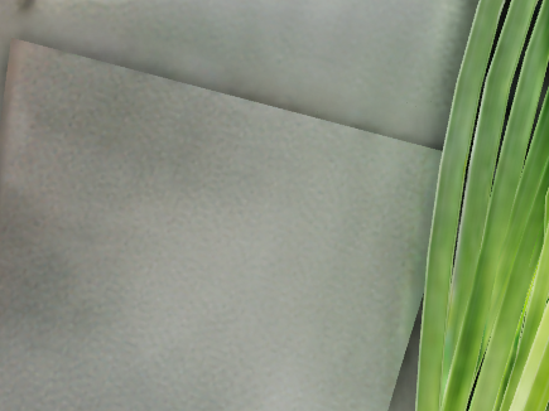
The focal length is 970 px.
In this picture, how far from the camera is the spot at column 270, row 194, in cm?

25.1

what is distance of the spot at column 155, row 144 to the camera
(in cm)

25.5

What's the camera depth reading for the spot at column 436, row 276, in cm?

23.5

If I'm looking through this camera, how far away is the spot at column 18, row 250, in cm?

25.2

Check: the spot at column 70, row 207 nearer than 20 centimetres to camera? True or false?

False.

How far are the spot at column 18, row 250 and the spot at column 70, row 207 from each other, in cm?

1.7

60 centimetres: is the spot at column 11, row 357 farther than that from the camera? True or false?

False.

